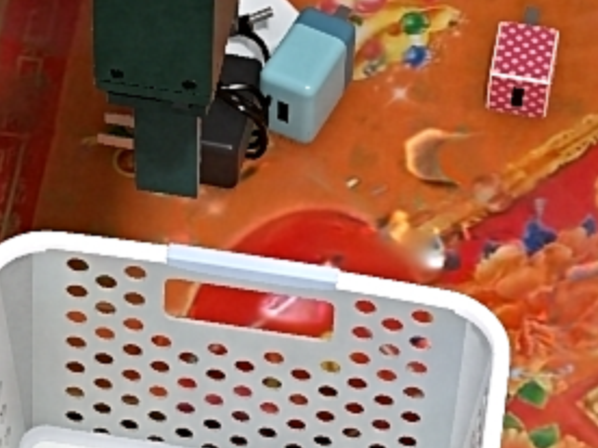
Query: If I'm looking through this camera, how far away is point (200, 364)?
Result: roughly 1.43 m
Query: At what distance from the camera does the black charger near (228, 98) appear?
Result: roughly 1.57 m
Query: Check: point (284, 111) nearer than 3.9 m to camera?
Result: yes
